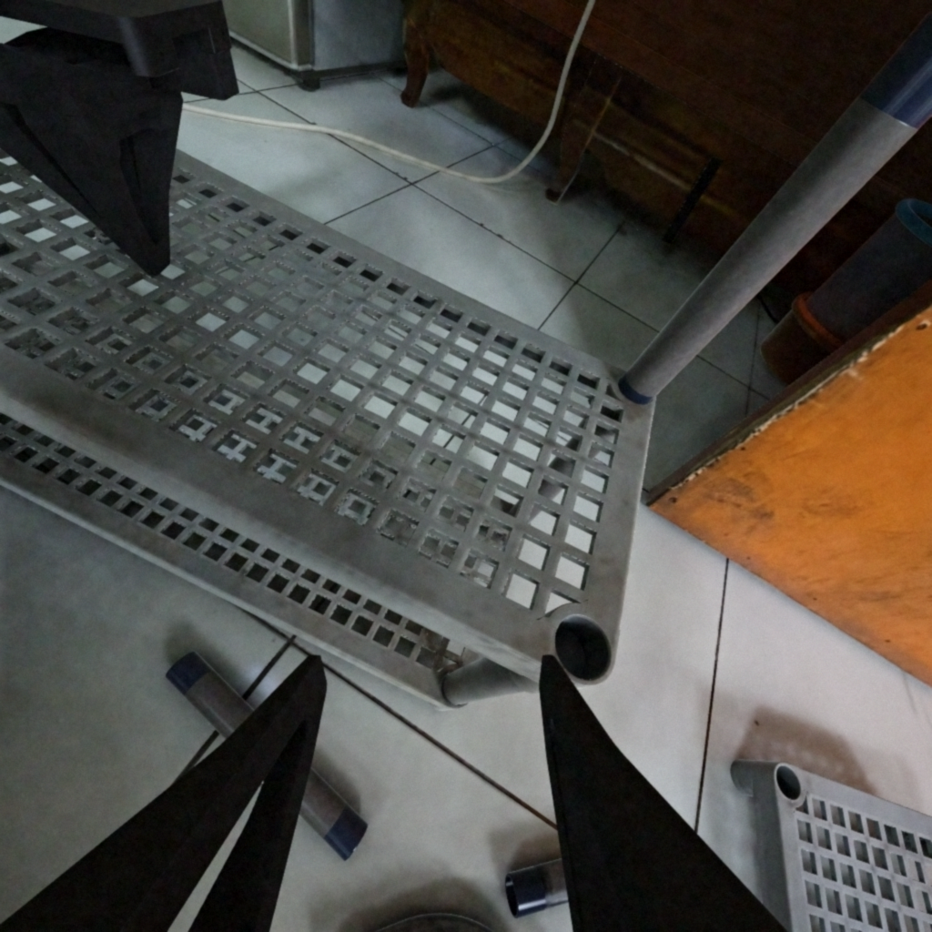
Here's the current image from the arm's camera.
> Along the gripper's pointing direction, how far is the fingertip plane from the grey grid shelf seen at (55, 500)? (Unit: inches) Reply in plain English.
8.1 in ahead.
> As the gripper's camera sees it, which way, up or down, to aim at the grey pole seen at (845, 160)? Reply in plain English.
Shift up, then it points at the grey pole seen at (845, 160).
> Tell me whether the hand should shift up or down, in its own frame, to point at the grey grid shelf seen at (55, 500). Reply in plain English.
For pointing at the grey grid shelf seen at (55, 500), the required vertical shift in the tool frame is down.
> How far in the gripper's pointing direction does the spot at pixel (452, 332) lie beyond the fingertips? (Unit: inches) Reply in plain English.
The spot at pixel (452, 332) is 7.5 in ahead.
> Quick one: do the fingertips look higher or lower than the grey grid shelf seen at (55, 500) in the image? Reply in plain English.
In the image, the fingertips appear lower than the grey grid shelf seen at (55, 500).
